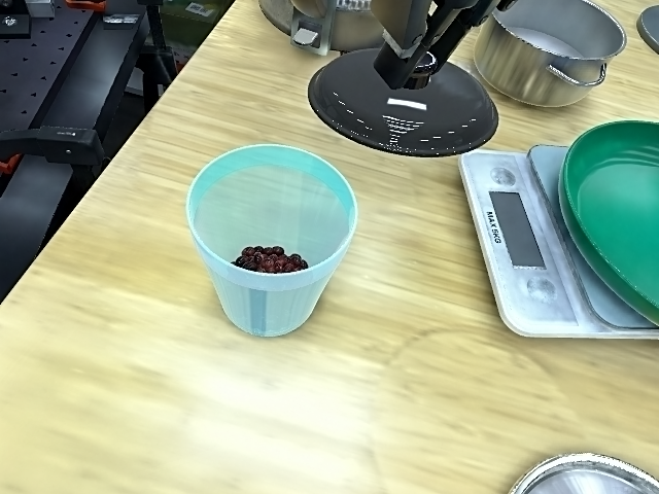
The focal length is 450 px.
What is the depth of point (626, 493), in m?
0.226
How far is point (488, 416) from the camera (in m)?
0.241
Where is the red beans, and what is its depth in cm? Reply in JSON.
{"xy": [267, 259], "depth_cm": 25.5}
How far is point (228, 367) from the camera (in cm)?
23.7
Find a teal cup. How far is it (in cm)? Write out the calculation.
Position in the image: (264, 197)
Edge pixels: (241, 147), (314, 308)
Apparent size = √((314 − 241)² + (308 − 147)²) = 177 px
True size ≈ 8.7 cm
Depth = focal length × true size / apparent size = 450 × 8.7 / 177 = 22.1 cm
